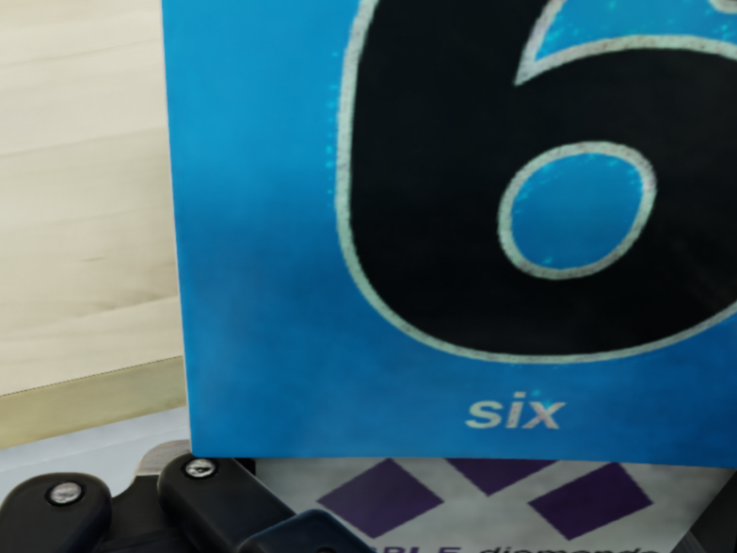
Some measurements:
Operator: Estimate the distance between the camera and the spot at pixel (583, 523). Report lengths in inches. Just the number.
Robot: 5.6
Operator: What distance separates the spot at pixel (454, 274) from the camera? Report lengths in inches. Just the number.
Robot: 3.5
Operator: Would you say the spot at pixel (72, 114) is behind the spot at pixel (688, 518), depth-wise, from the camera's view?
Robot: yes
Operator: Calculate the distance from the spot at pixel (454, 274) to the spot at pixel (688, 518). Report lengths in inches. Just the number.
Robot: 3.2
Operator: How far are the spot at pixel (99, 104) and the spot at pixel (222, 47) from each other? Report lengths in inches. Just the number.
Robot: 10.3
